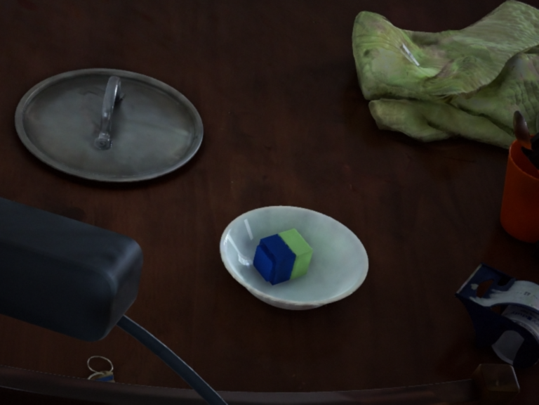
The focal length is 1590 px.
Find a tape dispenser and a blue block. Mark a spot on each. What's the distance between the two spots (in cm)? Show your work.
Tape dispenser: pixel (516, 320), depth ≈ 139.4 cm
Blue block: pixel (269, 264), depth ≈ 144.4 cm
Gap across the image ≈ 21.8 cm
Depth gap = 144.4 − 139.4 = 5.0 cm
Distance = √(gap across the image² + depth gap²) = √(21.8² + 5.0²) = 22.4 cm
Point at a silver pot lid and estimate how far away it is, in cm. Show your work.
Pixel: (88, 136)
Edge pixels: (14, 118), (203, 132)
Apparent size = √((203 − 14)² + (132 − 118)²) = 190 px
Actual size ≈ 19.2 cm
Depth = focal length × actual size ÷ apparent size = 1590 × 19.2 ÷ 190 = 160.7 cm
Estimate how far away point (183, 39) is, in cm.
177.3
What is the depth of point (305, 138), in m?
1.652
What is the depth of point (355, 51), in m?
1.710
